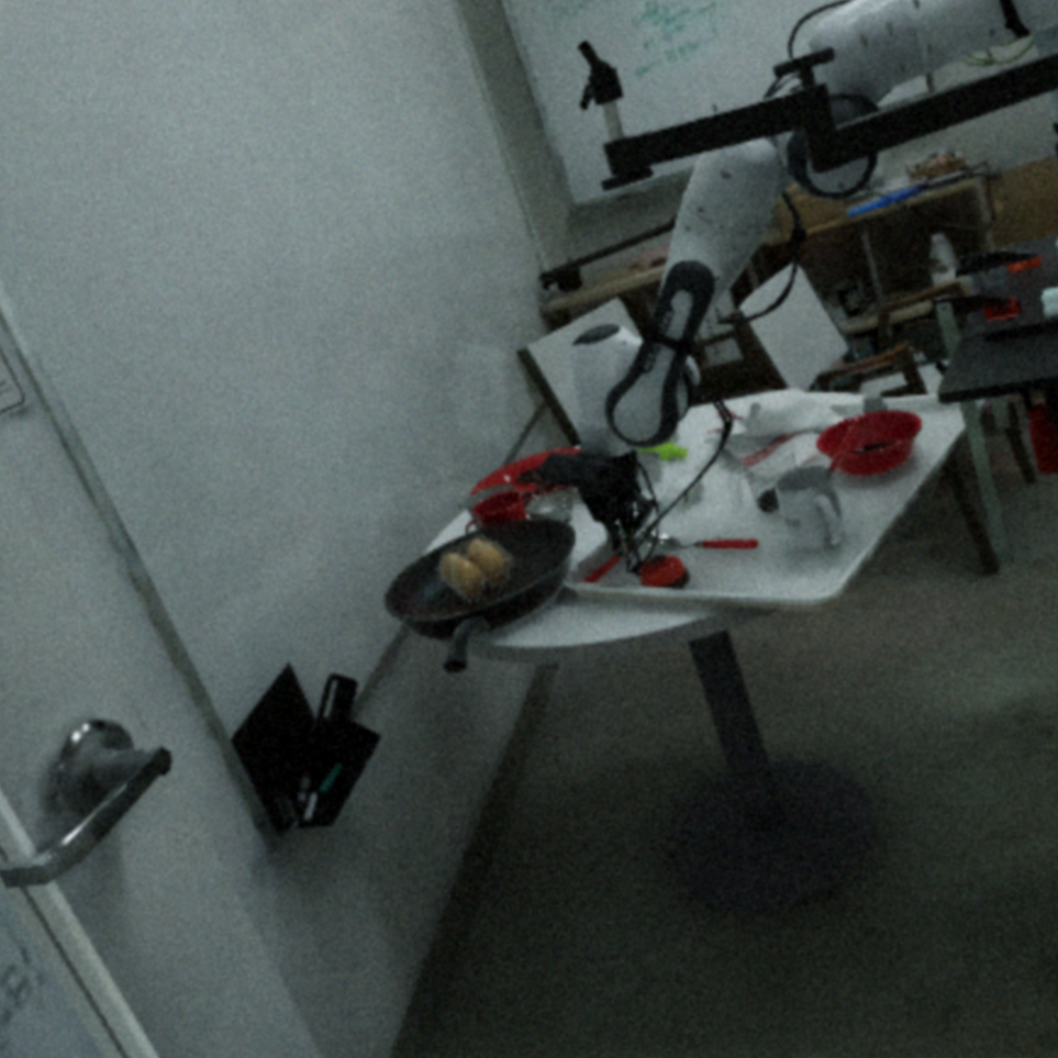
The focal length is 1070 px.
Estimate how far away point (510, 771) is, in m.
2.418
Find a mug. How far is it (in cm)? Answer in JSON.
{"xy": [810, 535], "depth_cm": 144.8}
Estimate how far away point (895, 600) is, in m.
2.685
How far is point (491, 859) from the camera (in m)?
2.213
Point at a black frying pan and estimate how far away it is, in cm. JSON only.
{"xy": [522, 598], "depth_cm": 152.6}
